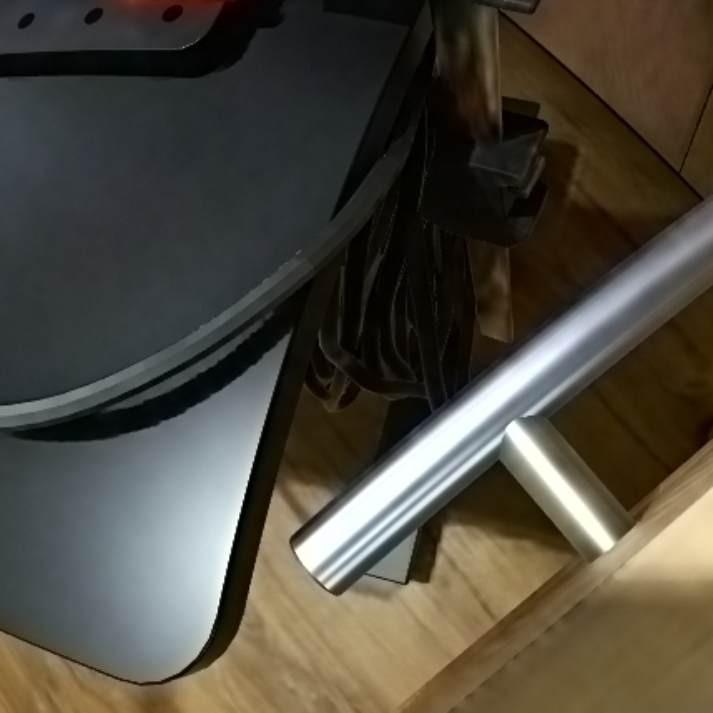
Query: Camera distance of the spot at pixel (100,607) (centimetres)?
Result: That's 15.2 cm.
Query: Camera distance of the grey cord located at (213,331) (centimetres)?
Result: That's 14.4 cm.
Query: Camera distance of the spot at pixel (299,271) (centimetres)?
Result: That's 14.9 cm.
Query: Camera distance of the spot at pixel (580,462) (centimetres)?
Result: That's 10.3 cm.
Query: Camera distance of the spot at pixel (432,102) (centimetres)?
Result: That's 20.4 cm.
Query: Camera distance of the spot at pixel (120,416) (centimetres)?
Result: That's 16.2 cm.
